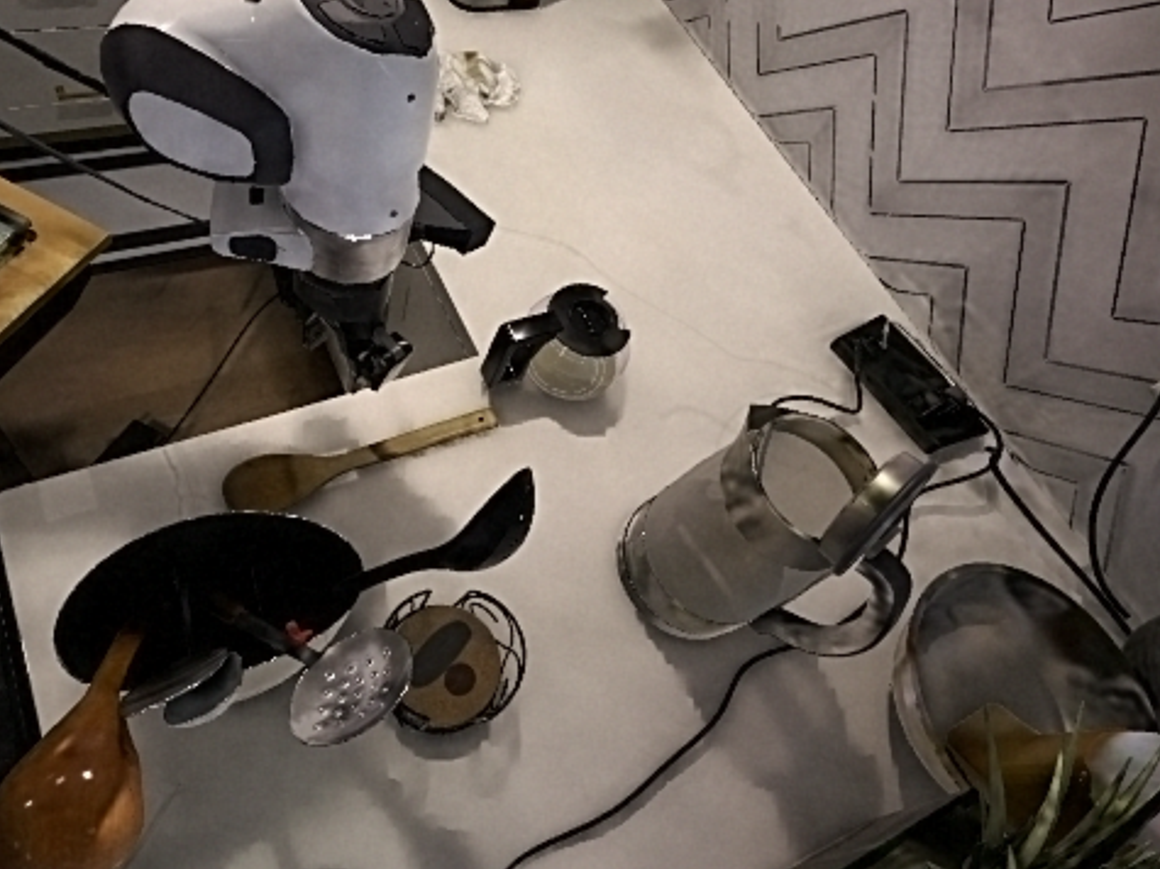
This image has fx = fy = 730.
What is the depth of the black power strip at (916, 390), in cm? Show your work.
True span ≈ 19.7 cm
Edge pixels: (859, 326), (964, 444)
Span in the image = √((964 - 859)² + (444 - 326)²) = 158 px
Depth = focal length × true span / span in the image = 730 × 19.7 / 158 = 91.0 cm
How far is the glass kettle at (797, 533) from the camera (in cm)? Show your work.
True span ≈ 22.0 cm
Edge pixels: (649, 500), (898, 556)
Span in the image = √((898 - 649)² + (556 - 500)²) = 255 px
Depth = focal length × true span / span in the image = 730 × 22.0 / 255 = 63.0 cm
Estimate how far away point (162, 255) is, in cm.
188.7
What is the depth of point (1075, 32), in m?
0.785
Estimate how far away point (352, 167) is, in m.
0.401
